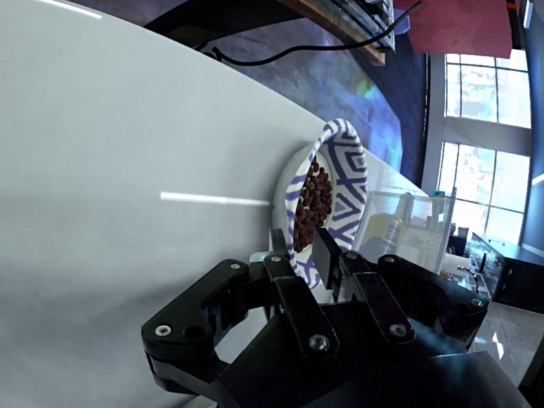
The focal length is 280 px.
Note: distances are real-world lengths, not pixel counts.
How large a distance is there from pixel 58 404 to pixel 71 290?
0.079 m

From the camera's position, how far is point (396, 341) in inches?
2.77

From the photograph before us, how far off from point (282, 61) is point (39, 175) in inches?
64.88

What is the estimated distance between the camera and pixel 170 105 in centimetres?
13.8

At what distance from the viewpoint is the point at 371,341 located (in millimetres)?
79

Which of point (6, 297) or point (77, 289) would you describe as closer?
point (6, 297)

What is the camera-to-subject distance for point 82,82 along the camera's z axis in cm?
9.8

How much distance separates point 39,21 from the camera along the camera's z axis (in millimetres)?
74

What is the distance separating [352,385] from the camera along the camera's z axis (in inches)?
1.63

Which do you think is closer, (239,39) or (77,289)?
(77,289)

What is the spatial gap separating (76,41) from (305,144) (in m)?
0.196

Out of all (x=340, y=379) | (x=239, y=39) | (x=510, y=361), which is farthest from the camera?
(x=239, y=39)

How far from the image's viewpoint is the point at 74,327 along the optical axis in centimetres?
11.2

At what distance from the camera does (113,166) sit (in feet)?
0.394

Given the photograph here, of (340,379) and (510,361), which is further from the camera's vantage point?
(510,361)

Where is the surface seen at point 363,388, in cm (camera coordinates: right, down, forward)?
(1.6, 3.1, 4.0)

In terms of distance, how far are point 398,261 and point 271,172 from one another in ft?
0.398

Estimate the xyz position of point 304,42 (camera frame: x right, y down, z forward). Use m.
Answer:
(0.228, -1.055, 1.651)

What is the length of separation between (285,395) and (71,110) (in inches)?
5.22

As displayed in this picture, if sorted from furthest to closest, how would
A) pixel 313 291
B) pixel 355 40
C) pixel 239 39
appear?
pixel 239 39, pixel 355 40, pixel 313 291

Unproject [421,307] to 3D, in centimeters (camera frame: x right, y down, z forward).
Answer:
(7.1, 4.8, 11.5)

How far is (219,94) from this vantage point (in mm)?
163

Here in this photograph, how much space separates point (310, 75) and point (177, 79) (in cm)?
184.0
